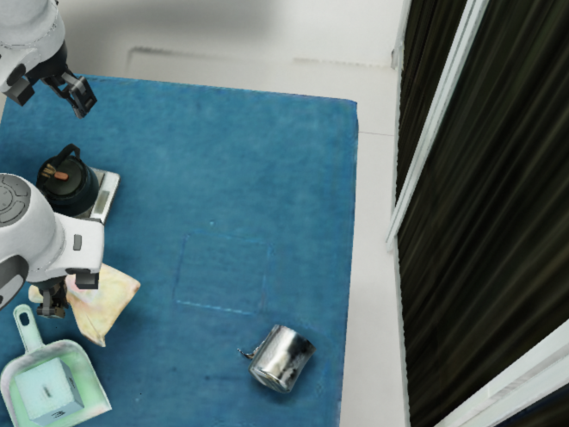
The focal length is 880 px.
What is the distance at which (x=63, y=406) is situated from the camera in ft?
4.01

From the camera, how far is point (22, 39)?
1.04 m

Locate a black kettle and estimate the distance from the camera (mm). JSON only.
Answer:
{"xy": [80, 205], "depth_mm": 1350}

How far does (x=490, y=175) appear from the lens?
1202 millimetres

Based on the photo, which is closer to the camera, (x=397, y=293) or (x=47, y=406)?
(x=47, y=406)

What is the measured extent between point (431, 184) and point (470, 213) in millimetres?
307

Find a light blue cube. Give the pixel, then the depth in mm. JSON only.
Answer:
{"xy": [42, 383], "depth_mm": 1227}

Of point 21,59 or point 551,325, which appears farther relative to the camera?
point 21,59

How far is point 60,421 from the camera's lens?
4.196ft

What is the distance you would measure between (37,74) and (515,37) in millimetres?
605

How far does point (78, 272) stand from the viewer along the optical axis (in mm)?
1102

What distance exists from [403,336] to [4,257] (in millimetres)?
1160

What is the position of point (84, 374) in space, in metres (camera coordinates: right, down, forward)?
(-0.300, 0.241, 1.304)

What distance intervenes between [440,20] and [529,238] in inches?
25.68

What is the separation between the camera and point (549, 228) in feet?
3.15

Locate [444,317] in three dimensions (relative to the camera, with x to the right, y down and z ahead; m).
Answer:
(0.275, 0.179, 1.515)

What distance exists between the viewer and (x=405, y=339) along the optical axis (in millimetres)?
1927

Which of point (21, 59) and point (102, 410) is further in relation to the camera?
point (102, 410)

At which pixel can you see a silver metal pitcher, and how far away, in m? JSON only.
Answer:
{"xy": [279, 374], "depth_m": 1.243}

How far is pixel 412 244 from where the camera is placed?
71.97 inches
